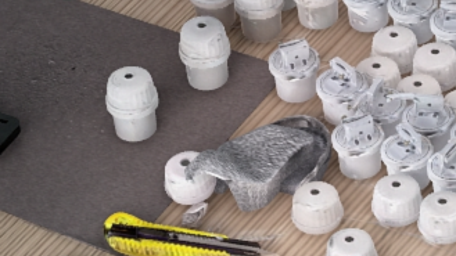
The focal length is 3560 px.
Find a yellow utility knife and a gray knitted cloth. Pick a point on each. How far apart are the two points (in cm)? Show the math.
Yellow utility knife: pixel (143, 233), depth ≈ 328.3 cm
Gray knitted cloth: pixel (252, 180), depth ≈ 330.6 cm
Difference in the image plane ≈ 11.1 cm
Depth difference = 330.6 - 328.3 = 2.3 cm
Straight-line distance = √(difference in the image plane² + depth difference²) = √(11.1² + 2.3²) = 11.3 cm
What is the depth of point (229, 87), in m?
3.473
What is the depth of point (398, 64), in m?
3.470
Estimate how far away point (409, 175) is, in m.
3.326
